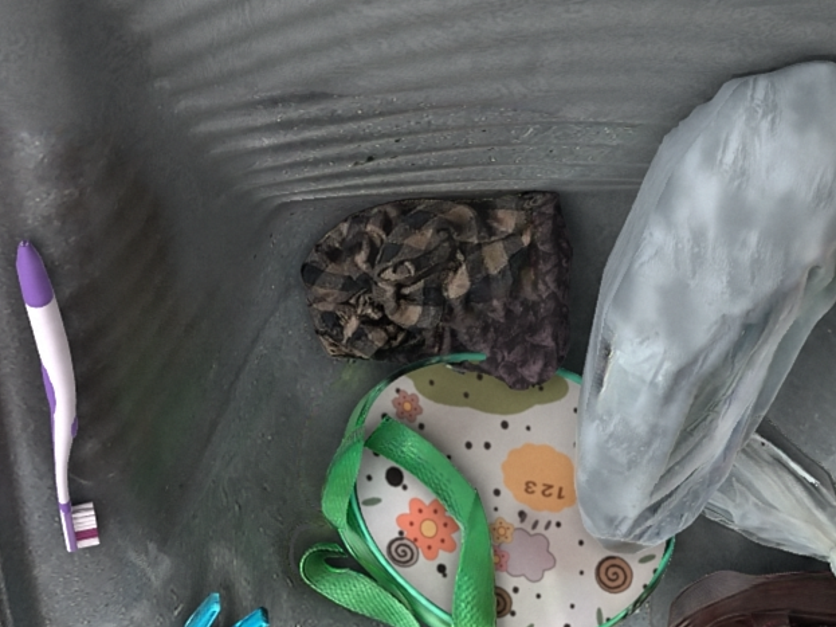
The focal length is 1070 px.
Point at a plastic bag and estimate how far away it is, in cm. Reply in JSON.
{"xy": [715, 304], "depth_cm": 48.9}
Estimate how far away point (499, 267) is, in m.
0.655
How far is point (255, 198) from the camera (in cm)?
58.1
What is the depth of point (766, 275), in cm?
48.5
